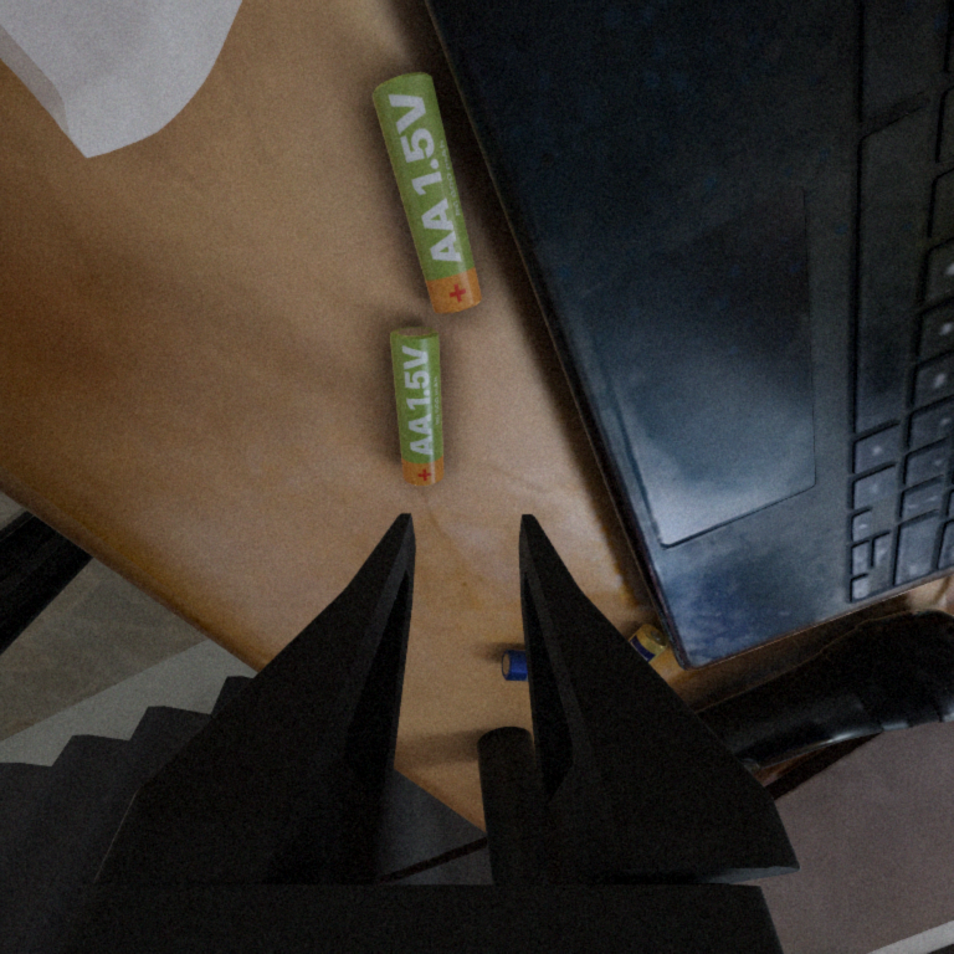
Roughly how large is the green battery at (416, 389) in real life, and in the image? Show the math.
Physical span ≈ 5.1 cm
Opposite edges: (414, 326), (420, 485)
Apparent span = √((420 − 414)² + (485 − 326)²) = 159 px
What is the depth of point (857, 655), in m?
0.220
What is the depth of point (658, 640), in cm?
21.3
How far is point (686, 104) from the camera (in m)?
0.100
